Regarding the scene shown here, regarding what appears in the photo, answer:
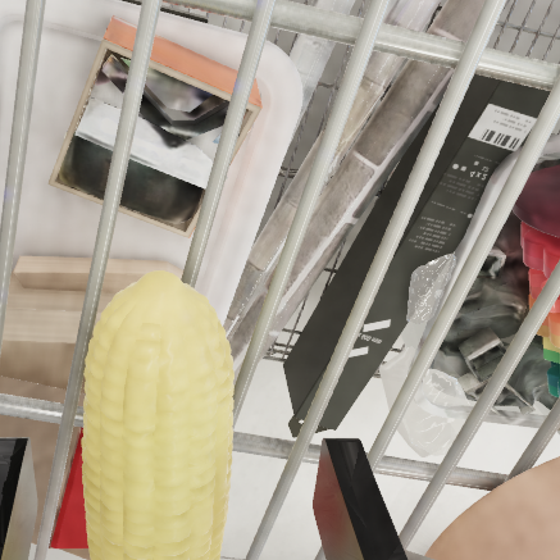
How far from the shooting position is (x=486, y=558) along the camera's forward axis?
174 millimetres

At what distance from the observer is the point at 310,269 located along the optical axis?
2.504 feet

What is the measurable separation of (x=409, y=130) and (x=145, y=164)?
33.4 cm

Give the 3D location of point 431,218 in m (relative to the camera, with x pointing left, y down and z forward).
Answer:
(-0.149, -0.067, 0.690)

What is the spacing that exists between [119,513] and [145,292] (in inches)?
1.83

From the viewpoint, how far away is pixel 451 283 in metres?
0.720

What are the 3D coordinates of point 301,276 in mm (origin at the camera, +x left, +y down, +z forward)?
(-18, -7, 766)

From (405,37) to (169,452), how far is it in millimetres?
89

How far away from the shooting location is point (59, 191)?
543 millimetres

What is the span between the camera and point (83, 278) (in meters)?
0.554

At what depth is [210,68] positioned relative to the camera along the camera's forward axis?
1.573ft

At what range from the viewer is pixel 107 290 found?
1.835 feet

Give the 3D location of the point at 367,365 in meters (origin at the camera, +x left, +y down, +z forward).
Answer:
(-0.093, 0.098, 0.770)

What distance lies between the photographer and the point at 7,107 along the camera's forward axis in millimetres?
496

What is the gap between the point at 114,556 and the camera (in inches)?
5.06

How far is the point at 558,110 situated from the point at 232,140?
6.3 cm
